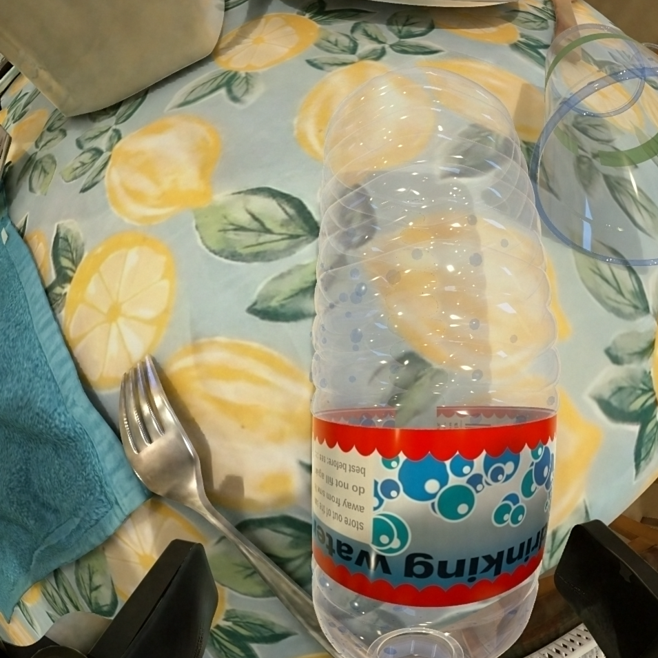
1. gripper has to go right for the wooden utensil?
yes
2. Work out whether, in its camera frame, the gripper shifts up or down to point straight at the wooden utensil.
up
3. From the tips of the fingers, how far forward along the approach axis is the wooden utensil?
0.105 m
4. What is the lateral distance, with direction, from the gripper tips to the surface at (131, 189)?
0.128 m to the left
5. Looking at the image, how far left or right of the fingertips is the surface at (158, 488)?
0.080 m to the left
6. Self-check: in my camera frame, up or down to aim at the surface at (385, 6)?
up
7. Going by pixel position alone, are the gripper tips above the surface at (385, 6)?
no
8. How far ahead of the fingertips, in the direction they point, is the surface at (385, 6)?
0.115 m
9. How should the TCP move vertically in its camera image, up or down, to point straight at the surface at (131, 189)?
up
